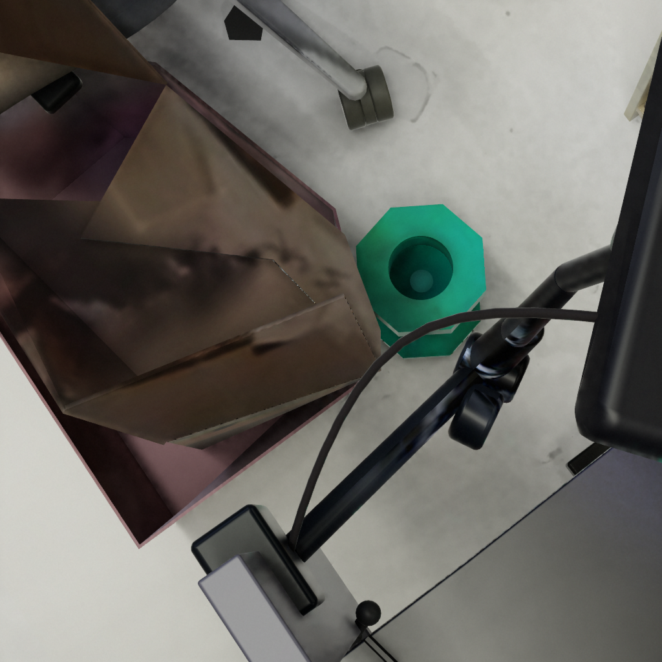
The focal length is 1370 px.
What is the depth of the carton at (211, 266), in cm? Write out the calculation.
Physical size ≈ 23.7 cm
Edges: (43, 382), (306, 202)
Apparent size = √((306 - 43)² + (382 - 202)²) = 319 px
Depth = focal length · physical size / apparent size = 1370 · 23.7 / 319 = 101.8 cm
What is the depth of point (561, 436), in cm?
153.1
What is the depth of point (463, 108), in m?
1.592
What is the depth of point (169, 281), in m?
1.038
